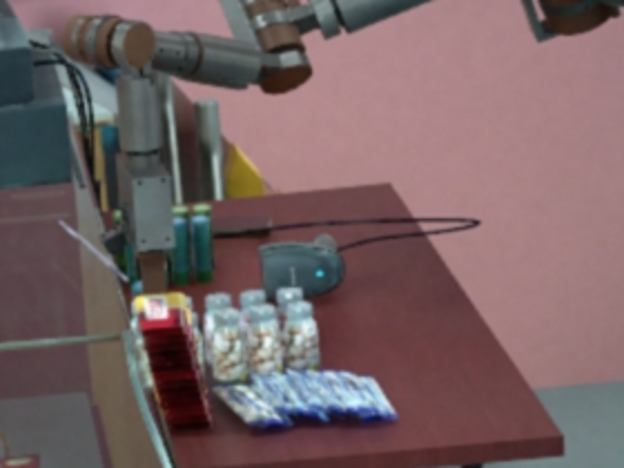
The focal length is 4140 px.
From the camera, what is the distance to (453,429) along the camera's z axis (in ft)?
14.339

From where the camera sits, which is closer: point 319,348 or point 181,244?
point 319,348

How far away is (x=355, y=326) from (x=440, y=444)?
1.645 ft

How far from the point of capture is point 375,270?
5047 millimetres

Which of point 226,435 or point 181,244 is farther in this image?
point 181,244

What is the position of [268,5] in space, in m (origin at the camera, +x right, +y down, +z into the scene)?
(-0.052, -0.272, 4.931)

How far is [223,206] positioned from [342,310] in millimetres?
592

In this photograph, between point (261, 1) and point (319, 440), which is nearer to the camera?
point (319, 440)

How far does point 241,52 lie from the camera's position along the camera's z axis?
4829mm

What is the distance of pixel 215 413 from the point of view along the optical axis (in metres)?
4.484

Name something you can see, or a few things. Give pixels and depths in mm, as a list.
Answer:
- candy jar (235, 348): 4572 mm
- grey barcode scanner (308, 264): 4907 mm

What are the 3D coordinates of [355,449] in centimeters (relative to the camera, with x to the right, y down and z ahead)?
(4.5, 22.5, 432.2)

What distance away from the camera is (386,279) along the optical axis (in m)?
5.001

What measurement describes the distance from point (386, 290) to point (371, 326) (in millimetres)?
161

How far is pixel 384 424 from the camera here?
440.3 cm

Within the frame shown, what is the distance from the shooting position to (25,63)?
5188mm

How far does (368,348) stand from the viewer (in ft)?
15.424

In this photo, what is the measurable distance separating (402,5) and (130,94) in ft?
1.408
